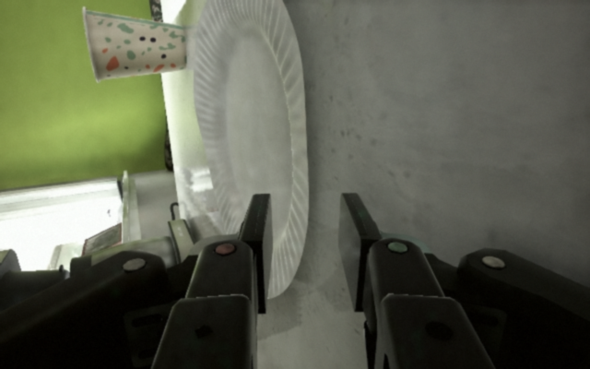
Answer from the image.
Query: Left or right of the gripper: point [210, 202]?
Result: left
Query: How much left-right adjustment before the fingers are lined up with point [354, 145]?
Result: right by 2.1 cm
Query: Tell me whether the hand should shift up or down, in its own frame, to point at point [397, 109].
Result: up
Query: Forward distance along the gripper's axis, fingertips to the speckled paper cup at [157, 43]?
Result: about 34.9 cm
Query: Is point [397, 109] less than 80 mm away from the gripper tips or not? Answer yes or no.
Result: yes
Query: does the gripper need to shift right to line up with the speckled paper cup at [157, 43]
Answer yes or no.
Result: no
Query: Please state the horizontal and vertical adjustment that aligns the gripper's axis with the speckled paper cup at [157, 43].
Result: left by 17.8 cm, then up by 8.4 cm
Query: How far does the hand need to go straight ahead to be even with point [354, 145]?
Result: about 2.6 cm
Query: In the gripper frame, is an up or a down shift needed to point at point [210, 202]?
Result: down
